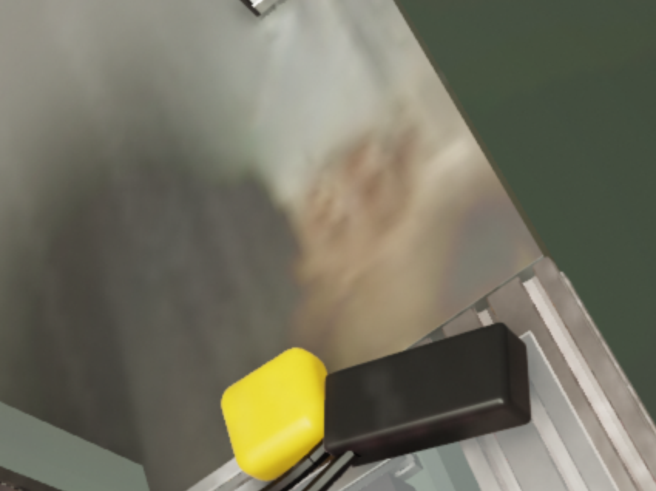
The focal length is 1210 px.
how long is the black block actually, not in the image
Answer: 11.2 cm
gripper aperture needed for the black block?
Answer: 5.3 cm
